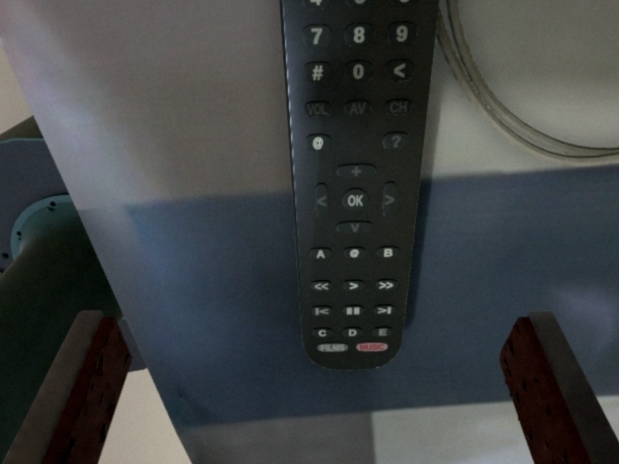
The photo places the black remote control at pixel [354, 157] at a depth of 0.187 m.
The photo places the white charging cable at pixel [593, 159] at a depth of 0.196 m.
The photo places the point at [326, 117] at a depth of 0.179 m.
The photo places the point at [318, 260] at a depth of 0.212 m.
